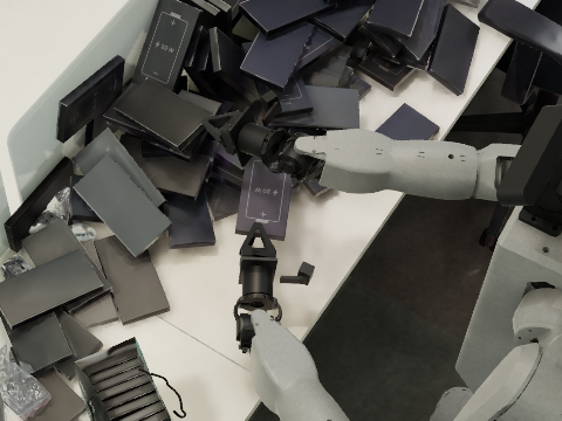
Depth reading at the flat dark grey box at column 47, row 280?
It's roughly 2.52 m from the lens.

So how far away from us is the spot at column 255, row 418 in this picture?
Close to 3.22 m.

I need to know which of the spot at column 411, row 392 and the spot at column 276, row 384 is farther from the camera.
It's the spot at column 411, row 392.

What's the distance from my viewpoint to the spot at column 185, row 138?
Estimated at 2.52 m.

